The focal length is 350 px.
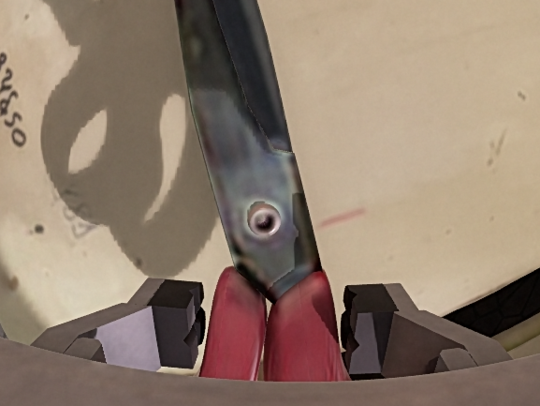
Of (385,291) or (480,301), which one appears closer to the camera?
(385,291)

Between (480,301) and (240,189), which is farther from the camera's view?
(480,301)

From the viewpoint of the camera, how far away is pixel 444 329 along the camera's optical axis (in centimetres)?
6.2

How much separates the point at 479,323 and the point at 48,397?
57.70 inches

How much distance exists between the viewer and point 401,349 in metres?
0.070

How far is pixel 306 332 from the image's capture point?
84 mm

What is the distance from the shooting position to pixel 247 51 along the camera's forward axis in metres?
0.079

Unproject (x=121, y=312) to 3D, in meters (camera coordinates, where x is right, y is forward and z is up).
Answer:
(-0.032, 0.069, -0.024)

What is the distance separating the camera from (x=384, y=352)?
0.075 m

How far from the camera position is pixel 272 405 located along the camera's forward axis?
35 mm

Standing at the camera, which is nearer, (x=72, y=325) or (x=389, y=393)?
(x=389, y=393)

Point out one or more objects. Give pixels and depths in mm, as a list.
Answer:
- red handled scissors (284, 271): 86 mm

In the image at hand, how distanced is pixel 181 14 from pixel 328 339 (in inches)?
3.49

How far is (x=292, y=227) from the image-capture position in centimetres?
8.4

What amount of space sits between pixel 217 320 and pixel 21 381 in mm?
55

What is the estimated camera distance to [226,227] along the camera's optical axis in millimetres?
85

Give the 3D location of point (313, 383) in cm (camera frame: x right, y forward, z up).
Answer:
(0.6, 4.0, -2.3)
